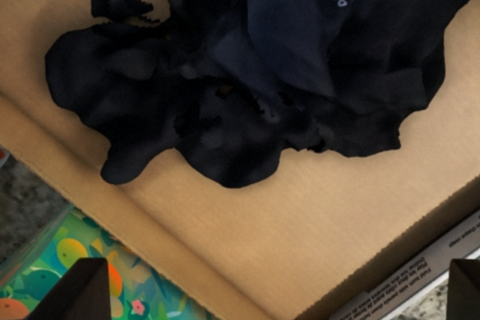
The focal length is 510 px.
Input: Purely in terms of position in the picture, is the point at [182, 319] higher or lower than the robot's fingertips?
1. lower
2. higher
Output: 1.
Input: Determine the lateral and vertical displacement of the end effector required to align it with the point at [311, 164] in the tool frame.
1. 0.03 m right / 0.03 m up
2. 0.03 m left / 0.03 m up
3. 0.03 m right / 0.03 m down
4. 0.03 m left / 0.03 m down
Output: 3.
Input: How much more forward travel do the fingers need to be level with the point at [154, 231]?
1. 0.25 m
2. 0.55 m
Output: 1.
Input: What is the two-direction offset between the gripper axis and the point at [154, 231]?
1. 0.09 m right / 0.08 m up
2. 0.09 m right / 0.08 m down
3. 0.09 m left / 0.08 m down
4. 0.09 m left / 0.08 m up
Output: 3.
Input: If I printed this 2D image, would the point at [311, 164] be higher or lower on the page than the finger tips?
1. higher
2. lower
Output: 1.
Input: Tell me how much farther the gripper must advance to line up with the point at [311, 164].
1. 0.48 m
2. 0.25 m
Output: 2.
